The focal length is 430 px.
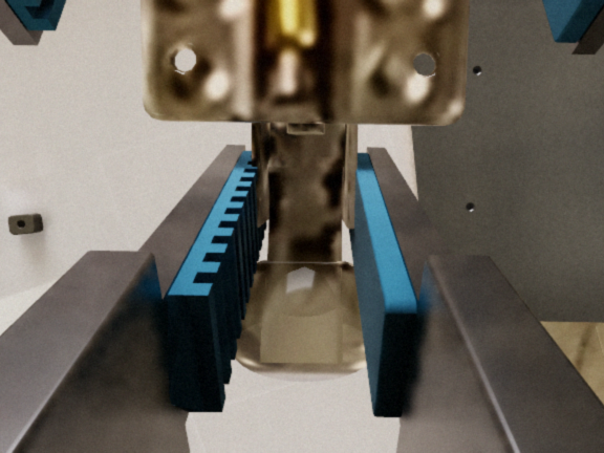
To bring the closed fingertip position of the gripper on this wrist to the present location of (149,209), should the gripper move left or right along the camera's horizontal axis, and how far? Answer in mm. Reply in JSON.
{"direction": "left", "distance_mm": 77}

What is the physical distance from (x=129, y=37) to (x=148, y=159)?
0.194 ft

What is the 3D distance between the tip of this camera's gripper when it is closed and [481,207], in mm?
596

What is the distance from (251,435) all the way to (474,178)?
51.2cm

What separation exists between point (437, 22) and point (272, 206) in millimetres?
44

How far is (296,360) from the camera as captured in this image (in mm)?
77

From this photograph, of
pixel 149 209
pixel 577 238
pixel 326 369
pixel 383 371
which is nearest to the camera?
pixel 383 371

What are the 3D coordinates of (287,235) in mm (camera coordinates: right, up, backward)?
(-3, -2, -86)

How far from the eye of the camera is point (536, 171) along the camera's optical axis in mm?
614

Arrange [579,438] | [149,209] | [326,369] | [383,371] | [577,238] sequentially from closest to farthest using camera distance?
1. [579,438]
2. [383,371]
3. [326,369]
4. [149,209]
5. [577,238]

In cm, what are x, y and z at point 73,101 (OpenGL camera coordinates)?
(-11.1, 6.1, -21.6)

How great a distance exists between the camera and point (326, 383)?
22.4 centimetres

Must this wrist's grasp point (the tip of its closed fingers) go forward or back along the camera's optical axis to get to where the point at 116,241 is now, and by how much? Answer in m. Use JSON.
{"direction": "forward", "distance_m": 0.134}

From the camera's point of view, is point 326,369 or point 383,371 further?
point 326,369

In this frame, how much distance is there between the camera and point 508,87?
606 mm

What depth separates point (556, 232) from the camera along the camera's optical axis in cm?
62.1

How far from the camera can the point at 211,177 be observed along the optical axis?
6.9cm

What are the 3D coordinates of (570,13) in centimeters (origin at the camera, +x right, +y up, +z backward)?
(3.8, 3.0, -5.9)

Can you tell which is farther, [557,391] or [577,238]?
[577,238]

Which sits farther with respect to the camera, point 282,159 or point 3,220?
point 3,220

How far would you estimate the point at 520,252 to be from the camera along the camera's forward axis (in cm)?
62.5

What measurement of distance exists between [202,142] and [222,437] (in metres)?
0.153

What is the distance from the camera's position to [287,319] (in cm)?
7.9

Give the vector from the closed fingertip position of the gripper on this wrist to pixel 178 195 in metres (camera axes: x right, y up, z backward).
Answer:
(-0.062, 0.008, -0.131)

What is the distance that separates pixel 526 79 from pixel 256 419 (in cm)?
60.0

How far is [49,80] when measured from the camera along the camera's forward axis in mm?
216
